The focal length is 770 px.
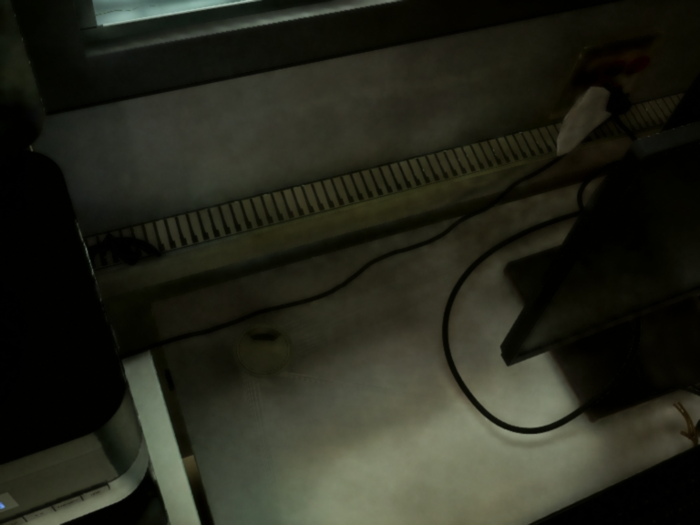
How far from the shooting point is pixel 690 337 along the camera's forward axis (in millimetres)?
1027

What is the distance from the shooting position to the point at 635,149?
50.9 cm

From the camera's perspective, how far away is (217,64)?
69.9cm

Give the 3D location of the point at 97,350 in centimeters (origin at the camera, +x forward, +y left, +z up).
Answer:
(41.6, 13.7, -4.8)

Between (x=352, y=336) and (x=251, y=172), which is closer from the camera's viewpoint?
(x=251, y=172)

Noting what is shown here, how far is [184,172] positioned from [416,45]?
0.919ft

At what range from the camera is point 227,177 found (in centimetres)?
85.9

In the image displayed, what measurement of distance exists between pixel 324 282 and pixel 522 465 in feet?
1.118

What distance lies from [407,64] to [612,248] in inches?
12.37

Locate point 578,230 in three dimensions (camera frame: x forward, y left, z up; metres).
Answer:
(0.596, -0.178, 0.025)

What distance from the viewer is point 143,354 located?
0.796m

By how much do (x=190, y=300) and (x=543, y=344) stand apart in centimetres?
45.2

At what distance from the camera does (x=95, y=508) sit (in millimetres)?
485

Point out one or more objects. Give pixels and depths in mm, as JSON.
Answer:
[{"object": "wall outlet", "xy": [620, 56], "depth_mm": 952}]

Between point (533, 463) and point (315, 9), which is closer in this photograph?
point (315, 9)

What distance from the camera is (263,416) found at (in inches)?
35.95

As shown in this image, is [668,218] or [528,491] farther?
[528,491]

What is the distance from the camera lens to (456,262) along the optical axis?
106.6 cm
